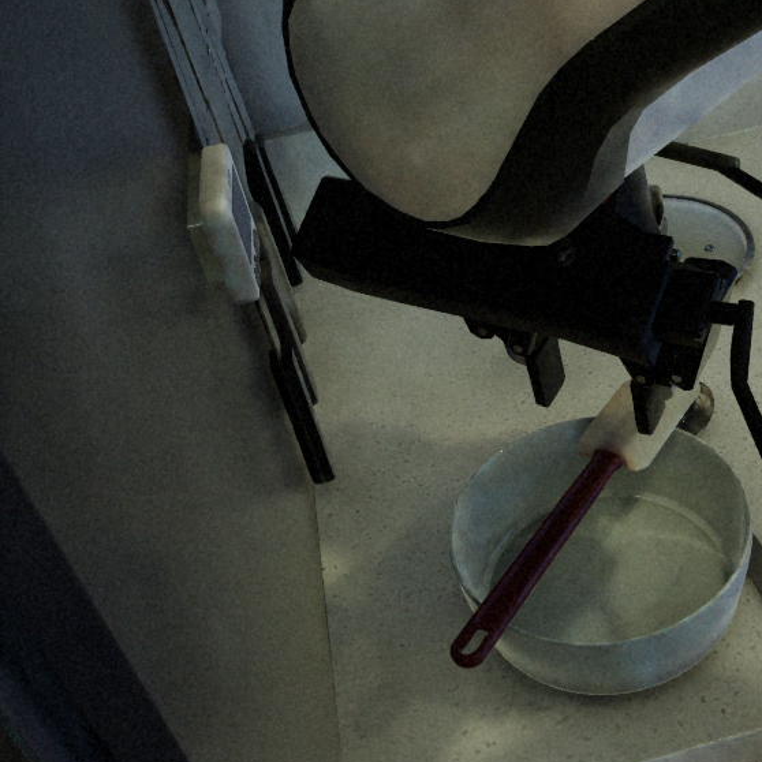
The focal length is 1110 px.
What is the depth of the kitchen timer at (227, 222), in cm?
60.7
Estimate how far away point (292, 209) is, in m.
1.052
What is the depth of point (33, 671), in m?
0.312
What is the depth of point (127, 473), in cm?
35.2
